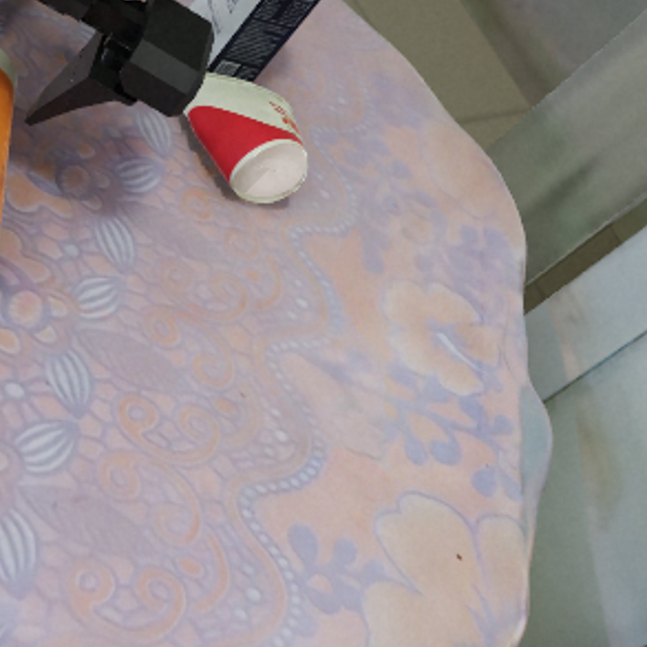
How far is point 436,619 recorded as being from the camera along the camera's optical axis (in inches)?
31.80

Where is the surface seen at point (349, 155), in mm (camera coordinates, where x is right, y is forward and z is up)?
(18, 998, 116)

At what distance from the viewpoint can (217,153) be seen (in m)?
0.88

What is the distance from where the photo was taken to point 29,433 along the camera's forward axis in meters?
0.71

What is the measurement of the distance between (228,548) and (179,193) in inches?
9.11

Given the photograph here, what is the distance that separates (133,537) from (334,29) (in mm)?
494

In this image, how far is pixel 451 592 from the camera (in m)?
0.82

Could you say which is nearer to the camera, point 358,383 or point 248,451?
point 248,451

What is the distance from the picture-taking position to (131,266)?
81.3 centimetres

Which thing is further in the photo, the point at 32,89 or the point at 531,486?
the point at 531,486

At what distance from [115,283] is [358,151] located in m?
0.27

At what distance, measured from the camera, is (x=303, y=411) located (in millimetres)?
831

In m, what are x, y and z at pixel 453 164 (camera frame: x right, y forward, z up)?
(0.096, 1.070, 0.118)

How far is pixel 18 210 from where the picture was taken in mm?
784

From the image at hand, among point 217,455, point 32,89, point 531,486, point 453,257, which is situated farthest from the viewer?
point 453,257

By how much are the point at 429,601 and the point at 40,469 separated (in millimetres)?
235

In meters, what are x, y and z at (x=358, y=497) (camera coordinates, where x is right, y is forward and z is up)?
(0.020, 0.820, -0.096)

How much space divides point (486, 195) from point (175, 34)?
40.1cm

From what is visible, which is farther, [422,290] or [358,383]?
[422,290]

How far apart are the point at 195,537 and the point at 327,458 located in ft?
0.37

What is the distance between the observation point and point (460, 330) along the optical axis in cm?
96.3

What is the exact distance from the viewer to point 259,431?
802mm

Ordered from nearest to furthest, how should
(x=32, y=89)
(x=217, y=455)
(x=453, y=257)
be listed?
(x=217, y=455) < (x=32, y=89) < (x=453, y=257)
